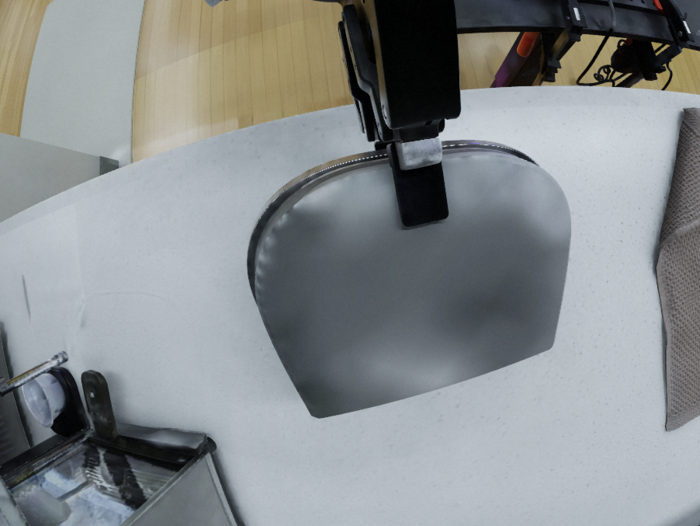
The nearer to the camera, of the surface at (175, 501) and the drip tray at (327, 282), is the drip tray at (327, 282).
Relative to the camera, the surface at (567, 16) sits at a depth of 0.268 meters.
From where the picture was taken, the surface at (426, 26) is about 0.091 meters away.
In this image, the depth of the surface at (88, 478) is roughly 0.217 meters.
The depth at the surface at (299, 195) is 0.156 meters.
The picture puts the surface at (457, 310) at a depth of 0.177 meters.
The z-distance from the camera to the surface at (6, 308) is 0.358 meters.
